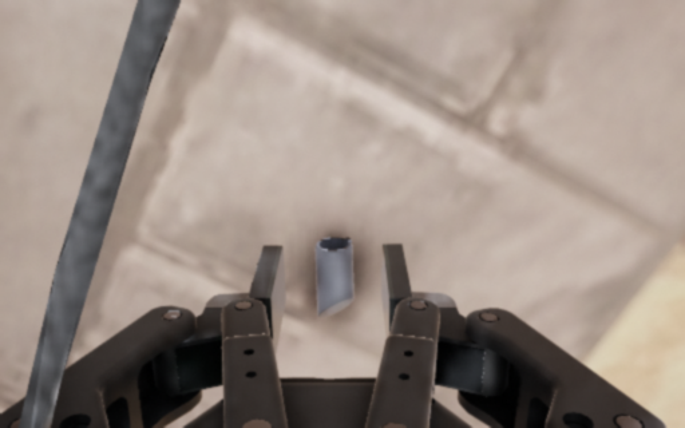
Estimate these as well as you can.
From this vantage point, how far off is point 359,392 in centimeters? -> 14.3
point 644,127 further than 56 cm from cam -> No
What depth would a depth sensor at the camera report for point 539,154 in centimeters? -> 24.6
What's the z-distance of point 502,411 from the camera in centimeters? -> 16.8
Q: distance between point 644,127 and point 353,135 in centimeters? -> 10.9
depth from camera for point 488,222
Give it in centimeters. -> 25.6
